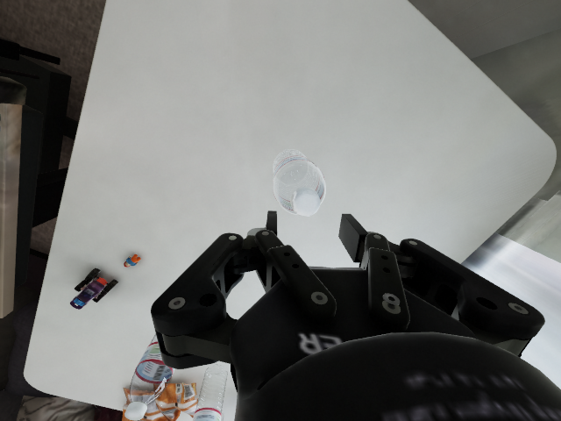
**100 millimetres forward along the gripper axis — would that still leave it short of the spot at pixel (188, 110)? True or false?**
True.

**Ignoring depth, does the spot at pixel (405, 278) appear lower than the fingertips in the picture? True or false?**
True.

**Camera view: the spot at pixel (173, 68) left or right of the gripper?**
Left.

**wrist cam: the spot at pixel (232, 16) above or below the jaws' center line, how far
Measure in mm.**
Up: 219 millimetres.

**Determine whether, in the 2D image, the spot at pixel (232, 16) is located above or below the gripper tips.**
Above.

